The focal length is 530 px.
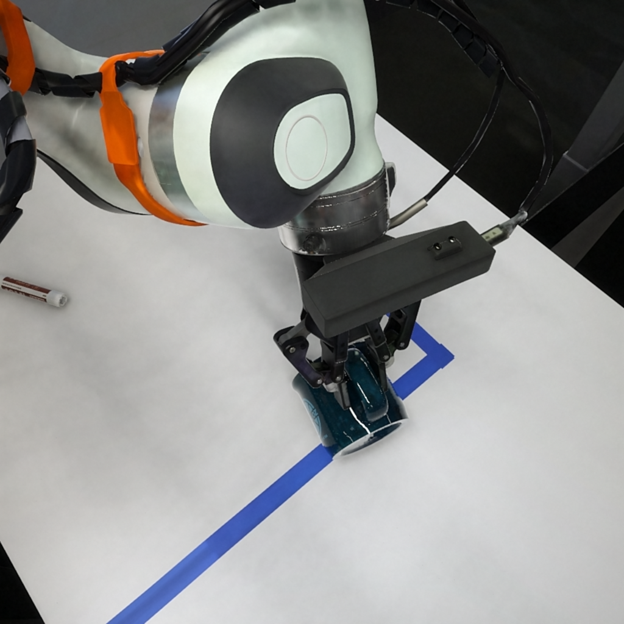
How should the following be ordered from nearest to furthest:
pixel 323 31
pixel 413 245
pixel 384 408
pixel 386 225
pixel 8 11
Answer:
pixel 8 11 → pixel 323 31 → pixel 413 245 → pixel 386 225 → pixel 384 408

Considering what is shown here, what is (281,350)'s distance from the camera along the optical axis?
443mm

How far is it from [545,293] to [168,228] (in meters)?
0.532

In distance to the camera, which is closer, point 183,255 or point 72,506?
point 72,506

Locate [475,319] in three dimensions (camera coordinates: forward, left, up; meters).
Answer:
(0.699, -0.217, -0.009)

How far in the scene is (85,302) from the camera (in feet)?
2.242

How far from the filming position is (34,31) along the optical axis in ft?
0.915

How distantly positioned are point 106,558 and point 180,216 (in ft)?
1.315

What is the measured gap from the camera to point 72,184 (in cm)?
33.9

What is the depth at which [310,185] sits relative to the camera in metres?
0.291

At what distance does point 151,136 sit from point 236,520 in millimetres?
424

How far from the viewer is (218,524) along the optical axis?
559 millimetres

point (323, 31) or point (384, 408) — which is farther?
point (384, 408)

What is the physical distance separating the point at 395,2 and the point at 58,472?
1.816 feet

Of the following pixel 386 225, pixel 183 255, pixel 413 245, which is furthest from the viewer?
pixel 183 255

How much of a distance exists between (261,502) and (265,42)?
17.99 inches

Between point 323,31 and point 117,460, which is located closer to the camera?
point 323,31

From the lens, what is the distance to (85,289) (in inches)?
27.29

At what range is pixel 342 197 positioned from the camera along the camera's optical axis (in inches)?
14.16

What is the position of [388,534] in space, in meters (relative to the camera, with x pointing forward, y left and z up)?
(0.563, -0.082, -0.237)

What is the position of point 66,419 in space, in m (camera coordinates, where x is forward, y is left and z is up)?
(0.607, 0.282, -0.124)

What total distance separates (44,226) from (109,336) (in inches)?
8.18

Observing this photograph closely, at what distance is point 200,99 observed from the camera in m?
0.259
